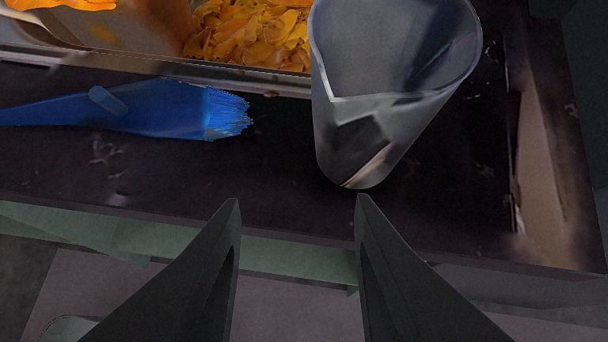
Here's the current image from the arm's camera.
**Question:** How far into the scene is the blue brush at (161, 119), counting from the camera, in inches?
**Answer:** 13.3 in

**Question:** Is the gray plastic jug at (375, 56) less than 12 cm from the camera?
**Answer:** No

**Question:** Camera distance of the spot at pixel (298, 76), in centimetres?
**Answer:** 36.9 cm

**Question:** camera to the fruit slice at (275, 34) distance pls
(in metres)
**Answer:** 0.452 m

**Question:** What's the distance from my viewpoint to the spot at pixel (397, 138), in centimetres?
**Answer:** 21.8 cm

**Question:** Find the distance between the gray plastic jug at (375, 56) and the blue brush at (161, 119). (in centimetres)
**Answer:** 20.3 cm

